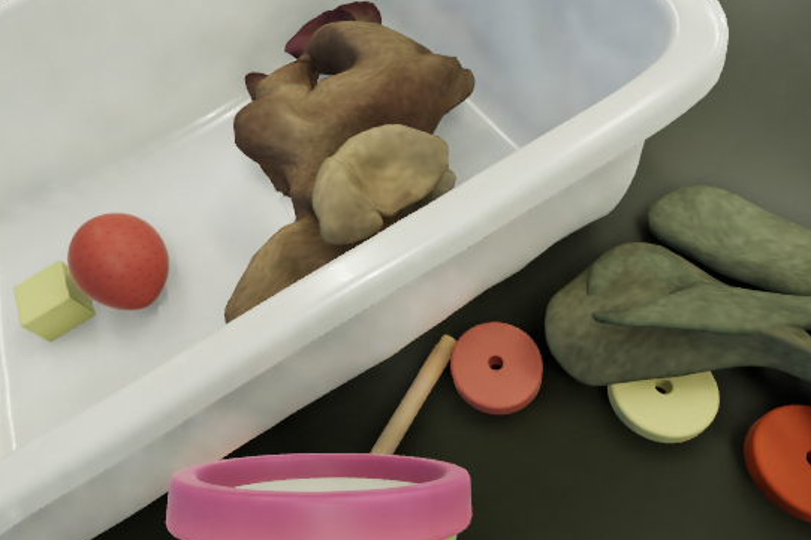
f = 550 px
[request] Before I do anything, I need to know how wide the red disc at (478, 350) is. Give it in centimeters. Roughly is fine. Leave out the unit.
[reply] 4
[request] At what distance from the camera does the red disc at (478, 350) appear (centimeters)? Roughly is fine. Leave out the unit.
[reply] 23
